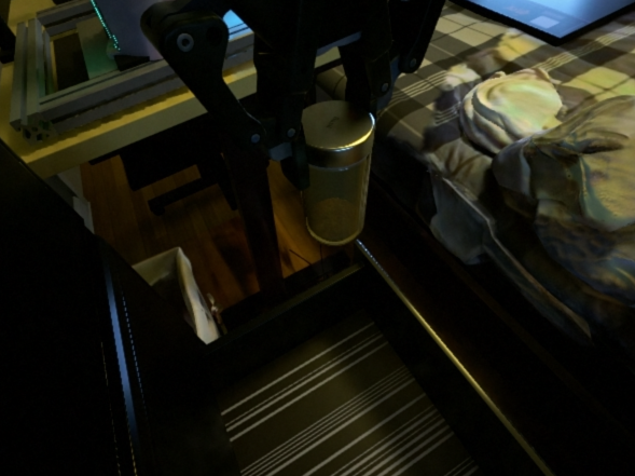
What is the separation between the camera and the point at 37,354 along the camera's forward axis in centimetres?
12.4

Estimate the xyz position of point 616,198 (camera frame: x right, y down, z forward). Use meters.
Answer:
(0.419, -0.057, 0.485)

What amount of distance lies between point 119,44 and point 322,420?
634 millimetres

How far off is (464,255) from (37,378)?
0.752 m

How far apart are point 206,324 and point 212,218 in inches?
35.21

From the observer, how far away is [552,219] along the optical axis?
22.70 inches

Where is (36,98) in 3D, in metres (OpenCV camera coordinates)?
(-0.403, -0.199, 0.448)

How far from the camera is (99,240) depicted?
0.249 meters

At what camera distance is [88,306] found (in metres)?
0.180

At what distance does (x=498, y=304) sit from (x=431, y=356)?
431 millimetres

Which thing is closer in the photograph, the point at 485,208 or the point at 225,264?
the point at 485,208

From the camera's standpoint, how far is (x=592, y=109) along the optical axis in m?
0.544

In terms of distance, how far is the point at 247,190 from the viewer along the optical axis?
2.468 feet

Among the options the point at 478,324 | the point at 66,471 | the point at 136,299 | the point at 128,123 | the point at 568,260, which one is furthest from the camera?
the point at 478,324

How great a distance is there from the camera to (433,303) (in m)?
1.194

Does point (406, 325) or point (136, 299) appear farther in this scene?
point (406, 325)

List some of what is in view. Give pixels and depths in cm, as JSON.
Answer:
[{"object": "container", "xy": [343, 215], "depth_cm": 20.5}, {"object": "clothes", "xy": [602, 191], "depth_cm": 49.0}]

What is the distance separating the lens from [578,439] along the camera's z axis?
698 mm
